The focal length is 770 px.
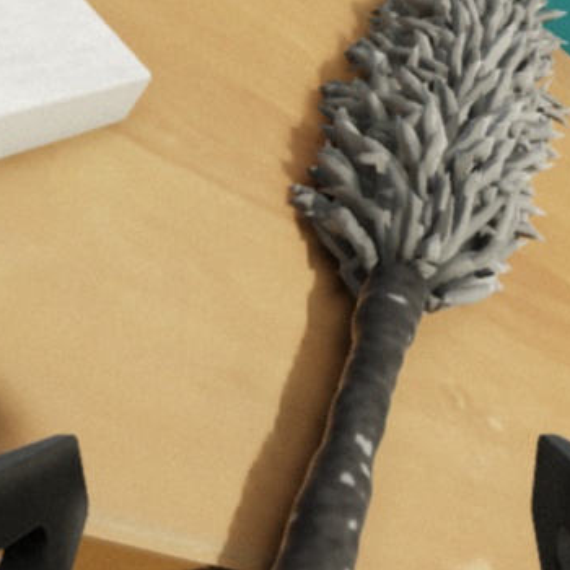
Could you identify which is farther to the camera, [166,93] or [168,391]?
[166,93]

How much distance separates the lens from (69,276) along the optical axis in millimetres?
241

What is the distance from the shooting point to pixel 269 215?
316mm

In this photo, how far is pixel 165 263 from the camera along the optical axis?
267 millimetres

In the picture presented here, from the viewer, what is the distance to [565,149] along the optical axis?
0.583 metres

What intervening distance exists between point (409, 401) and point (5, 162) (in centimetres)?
16.7

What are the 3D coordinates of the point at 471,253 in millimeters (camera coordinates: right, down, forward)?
(76, -13, 308)

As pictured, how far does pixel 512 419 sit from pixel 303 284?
4.55 inches

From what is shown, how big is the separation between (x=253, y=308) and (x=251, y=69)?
0.145 meters

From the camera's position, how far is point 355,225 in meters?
0.302

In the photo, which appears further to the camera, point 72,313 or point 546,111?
point 546,111

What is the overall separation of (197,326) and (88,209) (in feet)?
0.171

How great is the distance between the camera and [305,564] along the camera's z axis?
0.648ft

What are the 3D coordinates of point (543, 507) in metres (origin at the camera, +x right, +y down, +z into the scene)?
(0.037, 0.032, 0.107)

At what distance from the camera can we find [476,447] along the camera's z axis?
307mm

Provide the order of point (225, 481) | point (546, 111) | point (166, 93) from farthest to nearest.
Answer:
point (546, 111) > point (166, 93) > point (225, 481)

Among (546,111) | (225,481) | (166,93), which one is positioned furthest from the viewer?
(546,111)

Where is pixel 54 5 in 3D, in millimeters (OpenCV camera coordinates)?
(-76, -93, 271)

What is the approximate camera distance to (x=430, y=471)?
28.3 cm

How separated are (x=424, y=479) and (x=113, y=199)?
0.489ft

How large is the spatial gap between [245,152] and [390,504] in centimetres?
15.8

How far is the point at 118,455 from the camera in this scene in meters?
0.215
